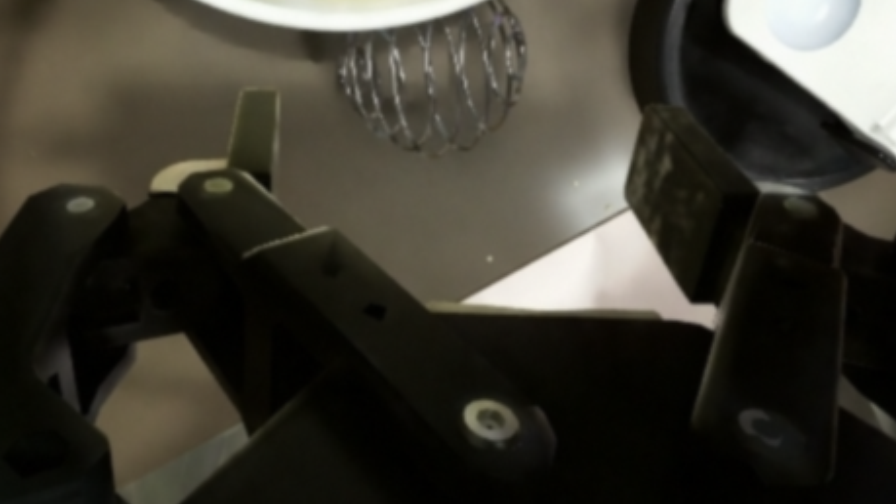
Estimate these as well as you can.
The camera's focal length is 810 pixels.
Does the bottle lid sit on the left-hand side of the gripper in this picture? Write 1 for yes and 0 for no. 0
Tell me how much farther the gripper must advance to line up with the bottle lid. 4.5 cm
